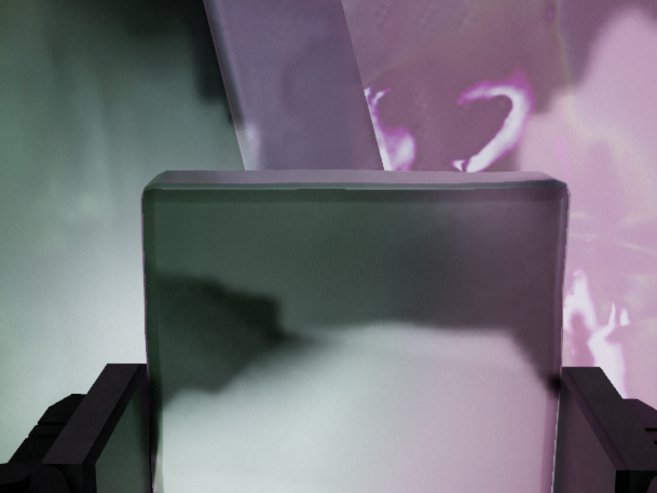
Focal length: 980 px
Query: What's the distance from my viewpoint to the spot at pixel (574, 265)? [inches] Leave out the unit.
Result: 9.8
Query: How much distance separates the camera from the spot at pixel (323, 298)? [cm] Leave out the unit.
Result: 13.8
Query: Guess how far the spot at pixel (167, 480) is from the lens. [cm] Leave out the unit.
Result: 14.5
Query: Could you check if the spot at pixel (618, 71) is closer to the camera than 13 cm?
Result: nope
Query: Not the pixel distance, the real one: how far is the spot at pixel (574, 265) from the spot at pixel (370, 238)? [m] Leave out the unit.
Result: 0.126
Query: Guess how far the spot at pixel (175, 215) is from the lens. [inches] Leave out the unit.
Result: 5.3
